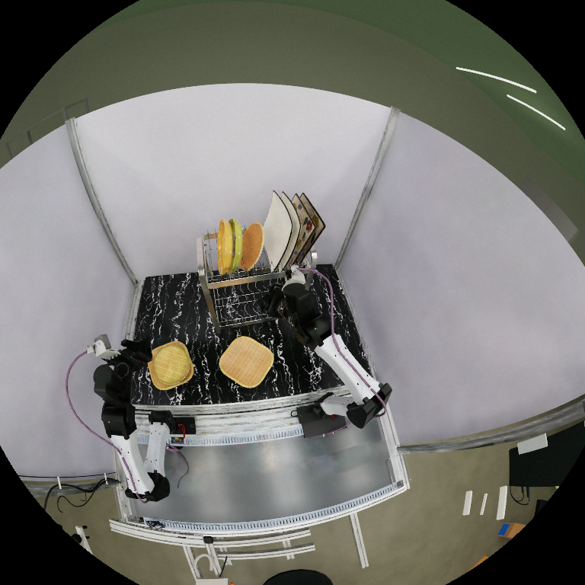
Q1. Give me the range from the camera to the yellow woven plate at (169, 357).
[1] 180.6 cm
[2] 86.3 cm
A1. [2]

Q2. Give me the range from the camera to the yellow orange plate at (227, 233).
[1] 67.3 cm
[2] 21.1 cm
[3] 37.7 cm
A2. [1]

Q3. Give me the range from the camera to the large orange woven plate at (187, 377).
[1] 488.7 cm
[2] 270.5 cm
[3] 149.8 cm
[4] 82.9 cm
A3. [4]

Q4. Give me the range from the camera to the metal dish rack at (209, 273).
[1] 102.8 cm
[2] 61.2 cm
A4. [1]

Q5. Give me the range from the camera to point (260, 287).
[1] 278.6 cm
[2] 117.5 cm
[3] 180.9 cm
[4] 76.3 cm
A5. [2]

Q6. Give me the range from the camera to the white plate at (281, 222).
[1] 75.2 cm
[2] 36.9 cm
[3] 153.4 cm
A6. [1]

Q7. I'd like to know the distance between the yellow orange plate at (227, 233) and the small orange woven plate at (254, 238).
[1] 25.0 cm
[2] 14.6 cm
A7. [2]

